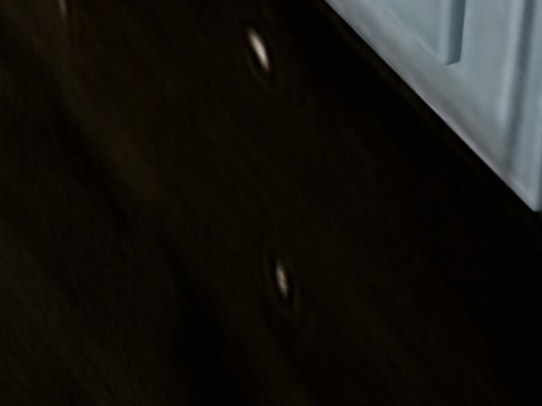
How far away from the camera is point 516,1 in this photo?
50.8 cm

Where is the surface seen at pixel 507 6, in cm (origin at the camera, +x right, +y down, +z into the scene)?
(4.0, -3.3, 51.1)

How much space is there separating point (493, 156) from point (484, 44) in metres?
0.021

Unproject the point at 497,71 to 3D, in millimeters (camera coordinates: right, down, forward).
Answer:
(39, -22, 521)

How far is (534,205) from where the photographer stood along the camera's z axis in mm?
523

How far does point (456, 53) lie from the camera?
0.530m

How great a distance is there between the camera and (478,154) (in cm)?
53.5

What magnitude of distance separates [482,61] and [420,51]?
0.072 feet

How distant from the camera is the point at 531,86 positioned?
512 millimetres

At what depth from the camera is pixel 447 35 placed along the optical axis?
527mm

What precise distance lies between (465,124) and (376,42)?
31mm

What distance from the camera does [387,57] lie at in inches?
21.88

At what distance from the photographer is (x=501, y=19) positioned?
0.514 meters

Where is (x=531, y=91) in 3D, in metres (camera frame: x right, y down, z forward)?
(0.044, -0.019, 0.512)

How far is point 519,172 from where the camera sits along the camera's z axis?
20.62 inches
